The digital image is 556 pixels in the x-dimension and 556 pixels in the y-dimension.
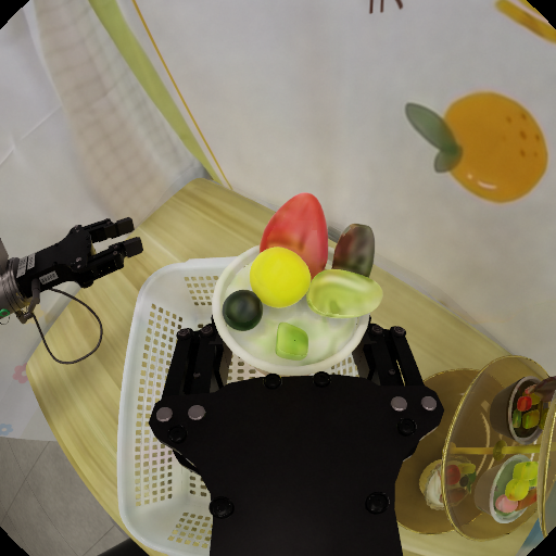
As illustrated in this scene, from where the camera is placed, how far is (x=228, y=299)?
0.091 meters

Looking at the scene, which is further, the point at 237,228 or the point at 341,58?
the point at 237,228

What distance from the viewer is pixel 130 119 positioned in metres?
0.343

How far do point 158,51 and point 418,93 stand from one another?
0.324 metres

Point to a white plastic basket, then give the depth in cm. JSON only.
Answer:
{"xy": [163, 517], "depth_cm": 18.3}

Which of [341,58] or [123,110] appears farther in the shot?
[123,110]

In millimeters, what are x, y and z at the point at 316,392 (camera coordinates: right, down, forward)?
(12, 35, 72)

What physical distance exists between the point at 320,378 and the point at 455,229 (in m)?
0.242

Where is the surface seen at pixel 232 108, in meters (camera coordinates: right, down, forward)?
(-0.056, -0.212, 0.269)

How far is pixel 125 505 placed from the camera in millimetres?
158

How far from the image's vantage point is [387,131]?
19.0 centimetres

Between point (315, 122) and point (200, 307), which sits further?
point (200, 307)

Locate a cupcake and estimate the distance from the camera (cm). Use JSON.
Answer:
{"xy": [291, 307], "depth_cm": 10.3}

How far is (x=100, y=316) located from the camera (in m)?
0.379

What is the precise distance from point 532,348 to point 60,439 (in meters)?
0.795

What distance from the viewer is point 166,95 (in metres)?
0.309

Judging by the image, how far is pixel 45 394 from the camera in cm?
30.4

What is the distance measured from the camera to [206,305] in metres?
0.341

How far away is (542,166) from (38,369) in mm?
759
